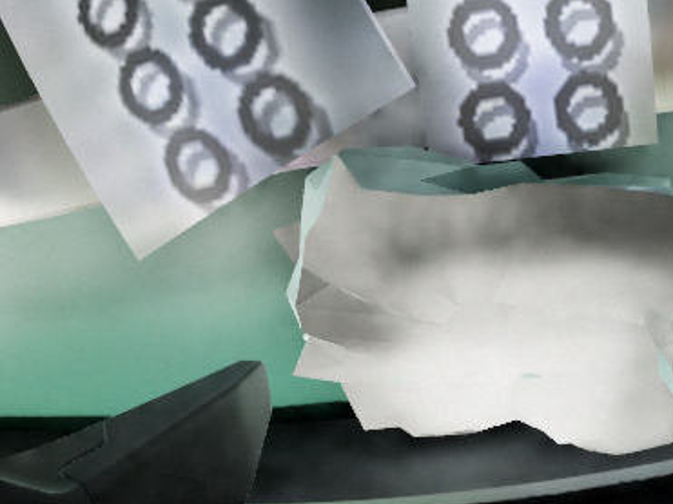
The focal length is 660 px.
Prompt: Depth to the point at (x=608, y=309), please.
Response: 116 mm

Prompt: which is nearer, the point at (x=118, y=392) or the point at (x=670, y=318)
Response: the point at (x=670, y=318)

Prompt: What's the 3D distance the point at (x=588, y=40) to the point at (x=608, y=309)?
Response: 52 mm

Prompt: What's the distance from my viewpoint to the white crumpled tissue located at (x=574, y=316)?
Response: 118 mm

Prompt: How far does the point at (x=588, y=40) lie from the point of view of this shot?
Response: 114 mm

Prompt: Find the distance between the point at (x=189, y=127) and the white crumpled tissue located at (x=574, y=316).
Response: 83 mm

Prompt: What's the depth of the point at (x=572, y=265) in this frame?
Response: 111 mm

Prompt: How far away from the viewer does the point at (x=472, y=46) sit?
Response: 119 mm

